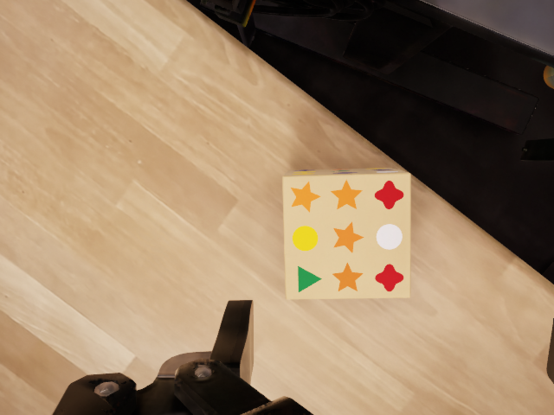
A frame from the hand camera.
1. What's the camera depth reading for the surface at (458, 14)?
Maybe 27.3 cm.
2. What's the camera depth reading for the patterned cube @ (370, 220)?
Maybe 23.6 cm.
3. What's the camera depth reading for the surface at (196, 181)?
Maybe 29.5 cm.
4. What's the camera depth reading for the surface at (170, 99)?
Maybe 29.0 cm.
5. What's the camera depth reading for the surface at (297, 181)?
Maybe 23.6 cm.
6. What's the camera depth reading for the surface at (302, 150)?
Maybe 29.0 cm.
